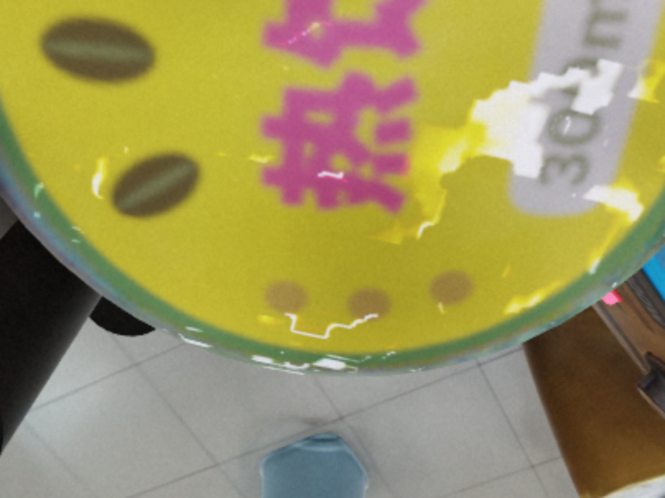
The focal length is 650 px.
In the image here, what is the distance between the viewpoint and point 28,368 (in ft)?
1.454

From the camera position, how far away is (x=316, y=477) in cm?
163.7

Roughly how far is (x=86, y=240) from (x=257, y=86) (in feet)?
0.103

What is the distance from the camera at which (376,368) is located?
0.091 metres

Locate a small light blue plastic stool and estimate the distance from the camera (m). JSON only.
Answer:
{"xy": [334, 488], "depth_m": 1.621}

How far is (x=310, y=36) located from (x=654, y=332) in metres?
0.255

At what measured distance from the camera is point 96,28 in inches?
2.66

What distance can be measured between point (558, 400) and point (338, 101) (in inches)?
20.62

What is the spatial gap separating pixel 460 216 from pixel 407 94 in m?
0.016

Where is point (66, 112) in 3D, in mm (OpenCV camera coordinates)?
(-30, -15, 73)

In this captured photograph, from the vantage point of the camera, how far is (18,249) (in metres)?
0.474

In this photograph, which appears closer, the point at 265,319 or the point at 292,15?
the point at 292,15

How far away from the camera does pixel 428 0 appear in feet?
0.210

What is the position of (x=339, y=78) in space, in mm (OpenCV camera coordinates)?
(1, -18, 68)

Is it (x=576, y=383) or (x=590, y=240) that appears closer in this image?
(x=590, y=240)

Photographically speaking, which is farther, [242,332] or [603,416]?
[603,416]

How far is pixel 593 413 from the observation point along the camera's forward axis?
507 mm

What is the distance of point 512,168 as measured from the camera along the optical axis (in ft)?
0.241
